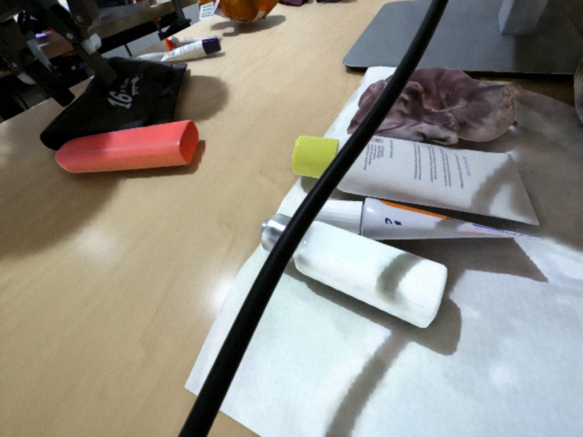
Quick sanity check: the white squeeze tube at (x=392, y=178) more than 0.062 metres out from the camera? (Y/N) Y
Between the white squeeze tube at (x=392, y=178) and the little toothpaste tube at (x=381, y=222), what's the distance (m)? Straight line: 0.030 metres.
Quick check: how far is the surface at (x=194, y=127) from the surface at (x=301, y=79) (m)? About 0.131 metres, straight-line.
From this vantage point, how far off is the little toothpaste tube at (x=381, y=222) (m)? 0.117 metres, roughly.
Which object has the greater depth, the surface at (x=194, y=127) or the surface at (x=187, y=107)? It would be the surface at (x=187, y=107).
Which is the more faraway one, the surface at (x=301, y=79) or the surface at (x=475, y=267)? The surface at (x=301, y=79) is the farther one.
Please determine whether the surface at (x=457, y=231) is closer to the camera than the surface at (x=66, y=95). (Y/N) Y
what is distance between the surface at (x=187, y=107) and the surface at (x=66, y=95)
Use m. I get 0.132 metres.
